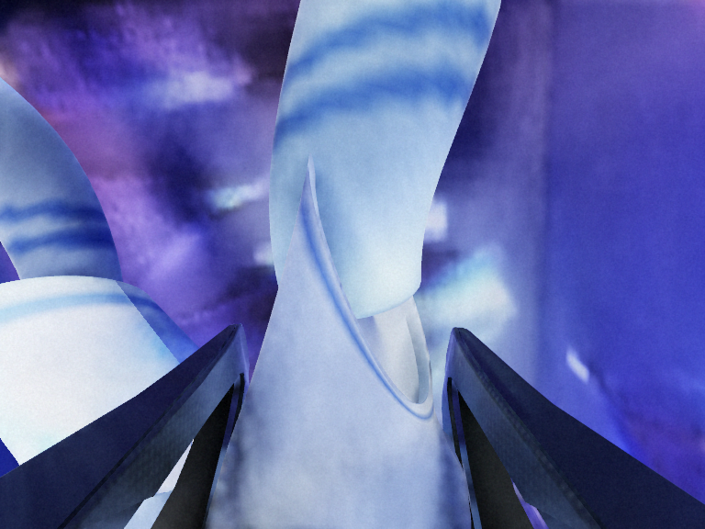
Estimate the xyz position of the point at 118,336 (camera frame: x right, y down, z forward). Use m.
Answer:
(-0.068, 0.021, 0.116)

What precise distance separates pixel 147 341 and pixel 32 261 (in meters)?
0.047

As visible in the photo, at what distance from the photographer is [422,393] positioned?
87 millimetres

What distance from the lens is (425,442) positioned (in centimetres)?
6.7

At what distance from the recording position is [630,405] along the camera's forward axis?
6.56 inches

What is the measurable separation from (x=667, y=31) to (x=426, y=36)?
11.7 cm

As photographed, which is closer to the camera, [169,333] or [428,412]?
[428,412]

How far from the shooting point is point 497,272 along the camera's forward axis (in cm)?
22.7

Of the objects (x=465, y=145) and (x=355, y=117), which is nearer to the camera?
(x=355, y=117)

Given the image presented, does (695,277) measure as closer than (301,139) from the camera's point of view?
No

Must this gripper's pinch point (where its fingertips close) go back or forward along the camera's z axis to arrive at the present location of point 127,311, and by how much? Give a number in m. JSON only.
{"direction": "forward", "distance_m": 0.020}

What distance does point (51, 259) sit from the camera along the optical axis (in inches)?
5.02

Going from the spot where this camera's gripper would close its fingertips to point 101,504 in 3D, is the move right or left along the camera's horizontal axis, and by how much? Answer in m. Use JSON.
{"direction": "left", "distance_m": 0.027}

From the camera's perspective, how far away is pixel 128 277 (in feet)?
0.743

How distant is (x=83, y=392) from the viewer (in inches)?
4.26

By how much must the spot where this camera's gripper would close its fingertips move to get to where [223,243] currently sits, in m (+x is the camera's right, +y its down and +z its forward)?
(-0.069, -0.033, 0.119)

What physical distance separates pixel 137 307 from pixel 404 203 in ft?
0.320

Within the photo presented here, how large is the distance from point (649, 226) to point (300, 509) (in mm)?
154

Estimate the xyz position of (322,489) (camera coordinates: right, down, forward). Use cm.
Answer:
(-0.4, 3.4, 6.0)

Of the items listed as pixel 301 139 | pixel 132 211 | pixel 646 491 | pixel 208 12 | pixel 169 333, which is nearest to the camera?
pixel 646 491

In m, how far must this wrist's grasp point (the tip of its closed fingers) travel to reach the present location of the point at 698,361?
0.122

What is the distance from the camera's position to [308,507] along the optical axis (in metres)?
0.061

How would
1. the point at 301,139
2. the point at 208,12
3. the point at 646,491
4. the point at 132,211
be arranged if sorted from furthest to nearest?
the point at 132,211 > the point at 208,12 > the point at 301,139 > the point at 646,491

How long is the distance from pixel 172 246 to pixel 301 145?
0.177m

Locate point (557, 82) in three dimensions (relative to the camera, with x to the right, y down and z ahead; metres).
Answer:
(0.096, -0.086, 0.188)

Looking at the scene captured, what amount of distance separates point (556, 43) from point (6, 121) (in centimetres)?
22.1

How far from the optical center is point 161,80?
196 millimetres
